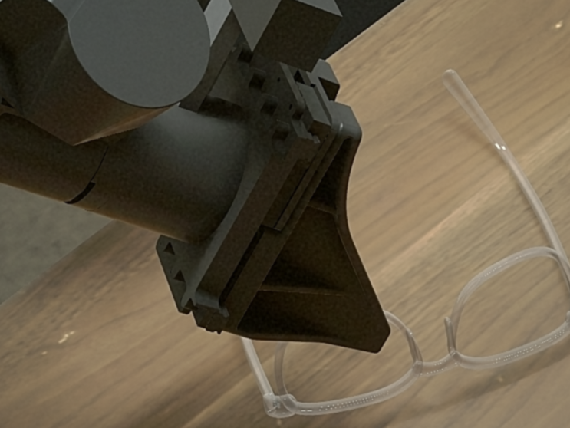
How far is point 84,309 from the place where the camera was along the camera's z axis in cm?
137.1

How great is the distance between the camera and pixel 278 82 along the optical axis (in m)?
1.221

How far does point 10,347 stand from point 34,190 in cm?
17.7

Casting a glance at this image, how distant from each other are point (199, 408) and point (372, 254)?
0.108m

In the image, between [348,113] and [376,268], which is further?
[376,268]

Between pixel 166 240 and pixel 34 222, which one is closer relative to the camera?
pixel 166 240

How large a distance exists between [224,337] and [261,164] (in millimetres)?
172

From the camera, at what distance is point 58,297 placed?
1.377m

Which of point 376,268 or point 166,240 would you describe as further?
point 376,268

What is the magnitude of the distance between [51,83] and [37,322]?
0.850 feet

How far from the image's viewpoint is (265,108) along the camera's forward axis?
1214 mm

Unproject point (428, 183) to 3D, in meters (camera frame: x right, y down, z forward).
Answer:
(0.063, -0.013, 1.401)

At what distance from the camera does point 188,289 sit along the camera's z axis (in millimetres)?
1224

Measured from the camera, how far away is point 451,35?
1460 millimetres

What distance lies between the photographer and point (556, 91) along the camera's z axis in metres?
1.430

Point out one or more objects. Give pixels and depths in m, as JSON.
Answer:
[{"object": "clear glasses", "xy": [532, 290], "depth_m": 1.305}]

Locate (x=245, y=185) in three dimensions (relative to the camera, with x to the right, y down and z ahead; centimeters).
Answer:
(-1.5, -1.1, 120.5)

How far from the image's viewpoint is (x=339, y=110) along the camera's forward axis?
3.985 ft
